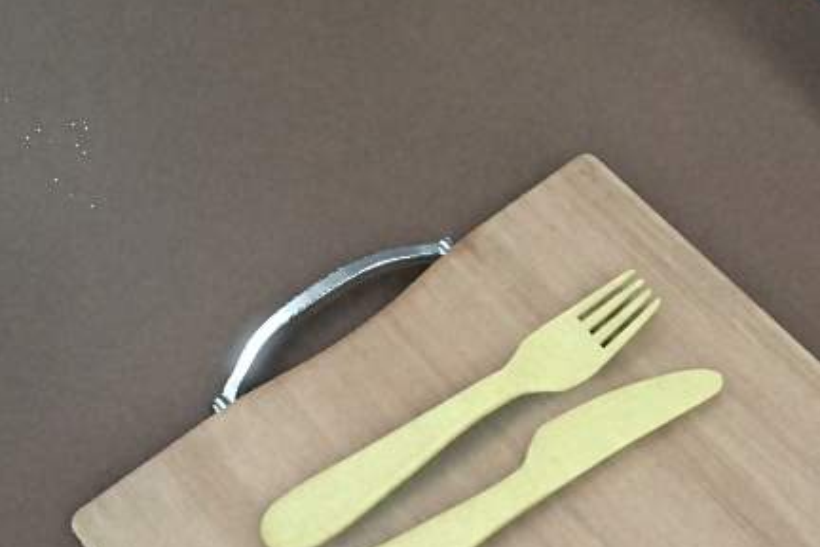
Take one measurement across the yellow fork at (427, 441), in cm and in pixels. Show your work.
Actual size ≈ 15.9 cm
Edges: (267, 546), (648, 298)
Size in the image = sqrt((648 - 267)^2 + (546 - 298)^2) = 455 px
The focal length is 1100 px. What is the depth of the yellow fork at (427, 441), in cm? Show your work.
Distance = focal length * actual size / size in the image = 1100 * 15.9 / 455 = 38.4 cm
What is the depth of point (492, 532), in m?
0.364
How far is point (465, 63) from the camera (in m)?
0.476
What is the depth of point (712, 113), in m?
0.467
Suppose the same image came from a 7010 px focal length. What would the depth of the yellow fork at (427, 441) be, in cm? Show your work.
Distance = focal length * actual size / size in the image = 7010 * 15.9 / 455 = 245.0 cm
